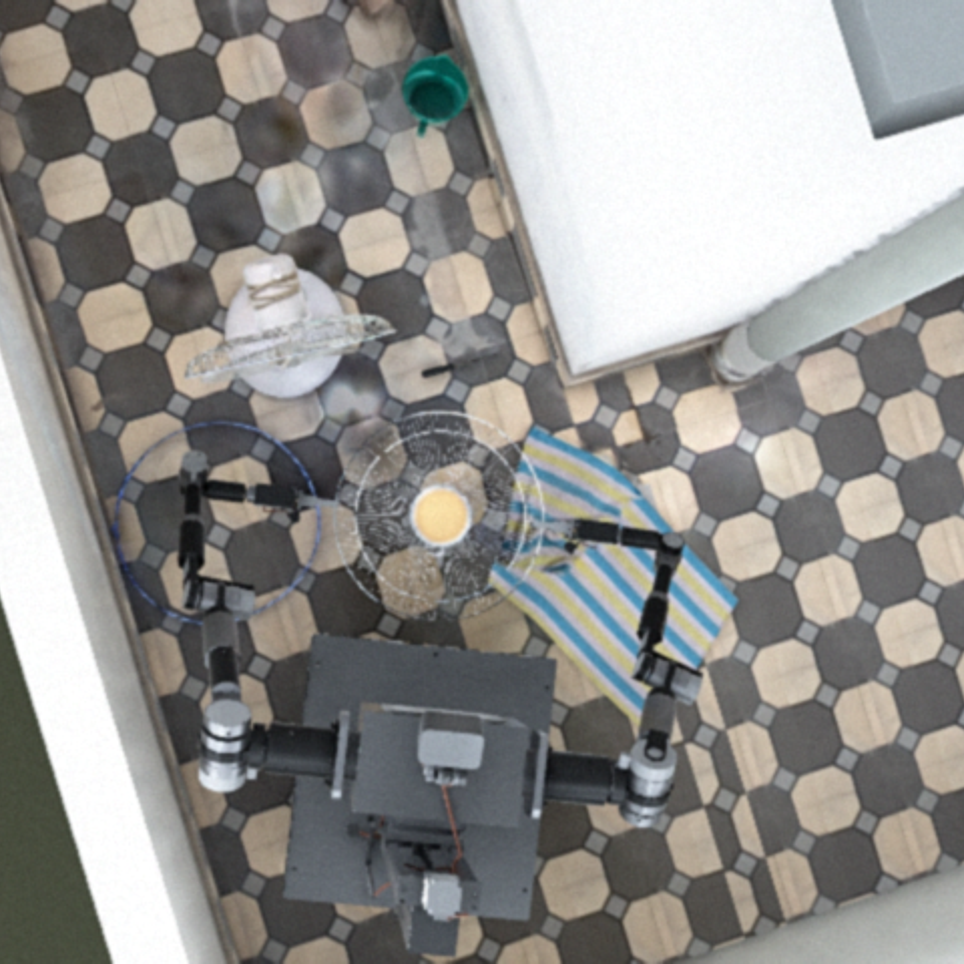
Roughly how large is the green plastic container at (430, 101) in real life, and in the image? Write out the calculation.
Real size ≈ 15.1 cm
Edges: (424, 58), (446, 122)
Size in the image = √((446 − 424)² + (122 − 58)²) = 68 px
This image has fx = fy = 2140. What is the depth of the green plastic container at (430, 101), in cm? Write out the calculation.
Depth = focal length × real size / size in the image = 2140 × 15.1 / 68 = 475.2 cm
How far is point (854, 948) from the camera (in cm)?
441.6
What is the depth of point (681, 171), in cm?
307.2
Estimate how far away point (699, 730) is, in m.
4.816
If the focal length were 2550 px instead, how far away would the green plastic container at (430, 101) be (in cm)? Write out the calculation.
Depth = focal length × real size / size in the image = 2550 × 15.1 / 68 = 566.2 cm
